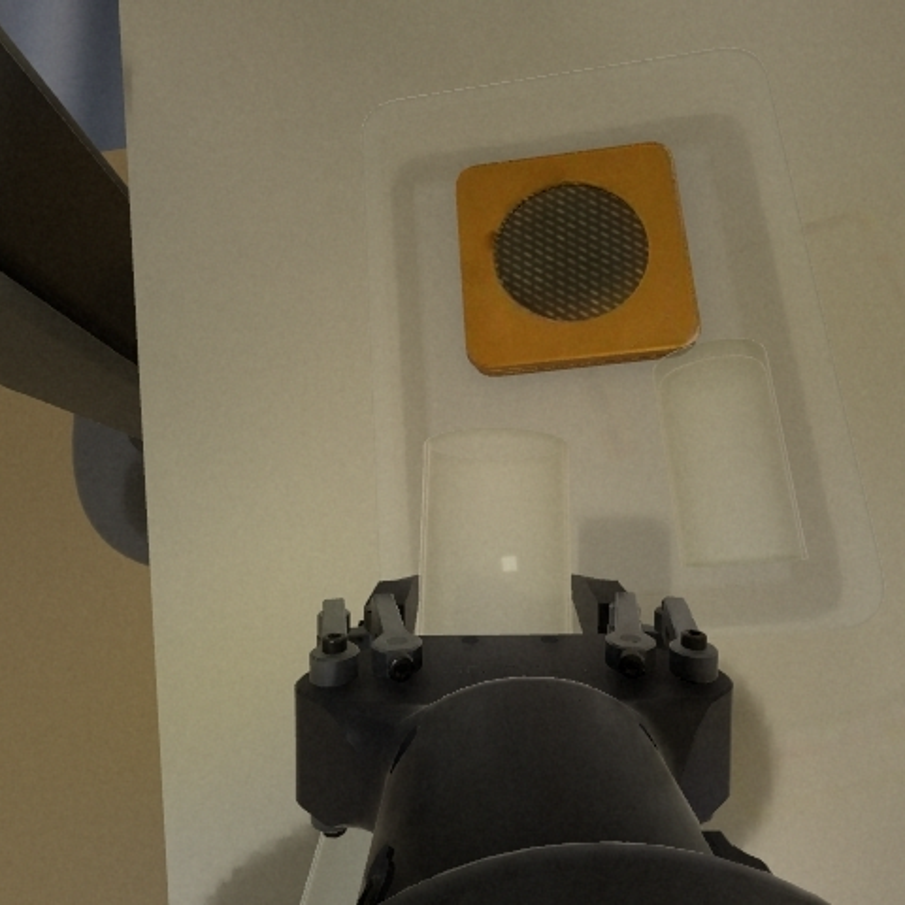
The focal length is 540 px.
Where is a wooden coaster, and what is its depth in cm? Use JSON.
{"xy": [574, 279], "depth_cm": 34.6}
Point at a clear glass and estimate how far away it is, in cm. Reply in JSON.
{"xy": [717, 513], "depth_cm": 27.0}
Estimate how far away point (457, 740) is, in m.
0.075
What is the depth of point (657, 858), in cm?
3.9
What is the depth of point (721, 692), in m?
0.109
